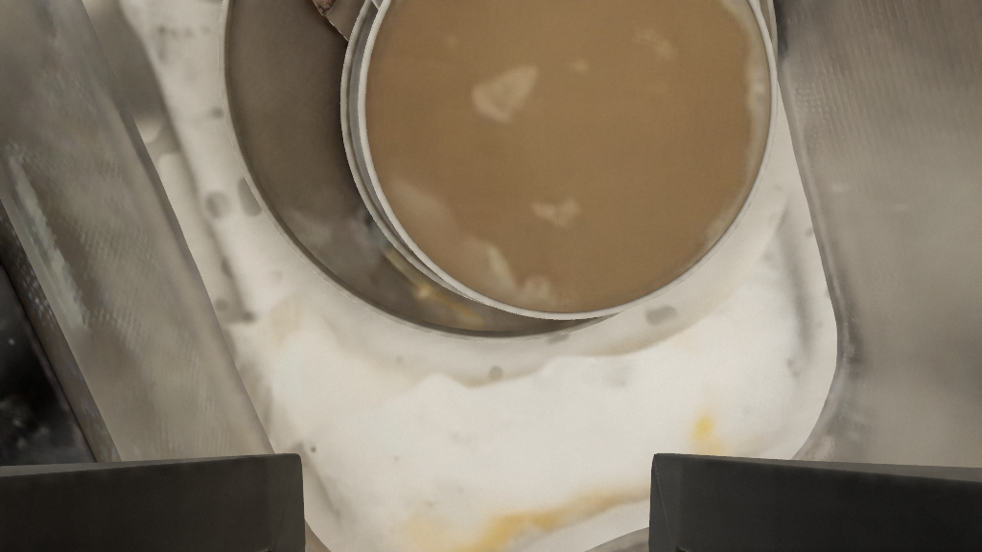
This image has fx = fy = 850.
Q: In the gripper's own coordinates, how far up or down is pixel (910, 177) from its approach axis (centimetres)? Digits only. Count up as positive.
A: +2.1
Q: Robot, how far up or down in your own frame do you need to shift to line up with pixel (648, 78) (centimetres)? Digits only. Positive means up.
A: +6.4
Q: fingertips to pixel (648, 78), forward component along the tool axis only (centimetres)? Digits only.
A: 25.9
